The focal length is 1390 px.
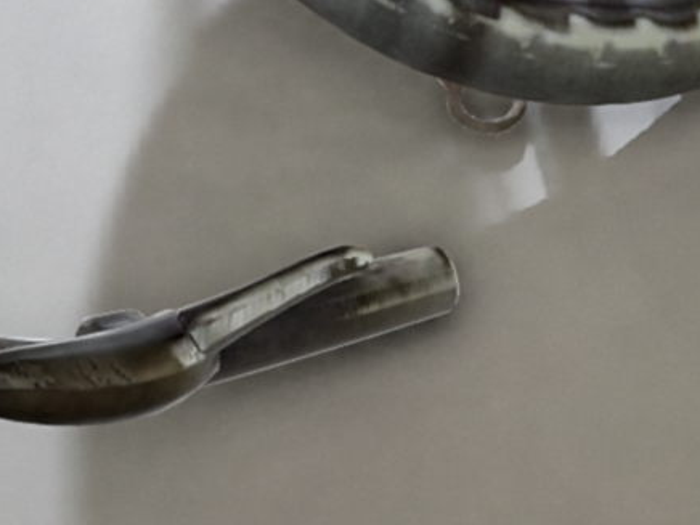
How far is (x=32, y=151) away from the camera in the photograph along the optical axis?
50.7cm

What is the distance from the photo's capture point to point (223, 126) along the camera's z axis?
1.679 feet

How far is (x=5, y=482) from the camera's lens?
44.8 centimetres

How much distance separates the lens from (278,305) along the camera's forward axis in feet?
1.34

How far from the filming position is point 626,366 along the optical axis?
0.46 m

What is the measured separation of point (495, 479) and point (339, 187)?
0.395ft

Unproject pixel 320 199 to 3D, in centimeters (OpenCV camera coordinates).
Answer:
(-1.0, -2.2, 49.6)

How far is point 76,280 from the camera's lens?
0.48 metres

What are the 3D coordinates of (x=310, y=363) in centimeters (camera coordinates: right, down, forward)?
(-1.3, 3.3, 46.6)

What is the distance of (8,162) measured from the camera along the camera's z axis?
0.50 metres

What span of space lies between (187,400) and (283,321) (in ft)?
0.16

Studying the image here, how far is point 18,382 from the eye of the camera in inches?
14.55

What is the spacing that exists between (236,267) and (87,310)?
5.1 centimetres

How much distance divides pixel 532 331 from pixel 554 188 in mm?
58

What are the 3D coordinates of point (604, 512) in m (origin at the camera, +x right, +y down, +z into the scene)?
(0.081, 0.079, 0.440)

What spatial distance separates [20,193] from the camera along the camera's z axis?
498mm
